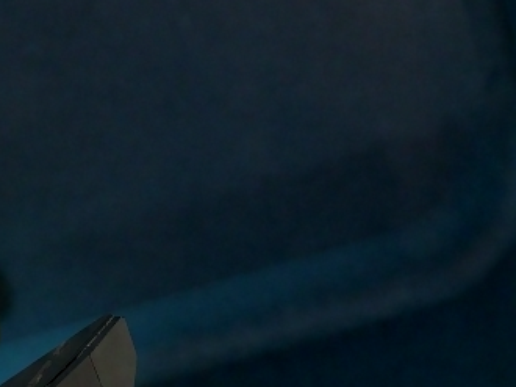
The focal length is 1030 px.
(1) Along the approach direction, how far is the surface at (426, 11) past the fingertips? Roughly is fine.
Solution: The surface at (426, 11) is 10 cm ahead.
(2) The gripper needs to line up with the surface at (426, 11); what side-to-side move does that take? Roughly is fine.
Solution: Looks like 2 cm right.
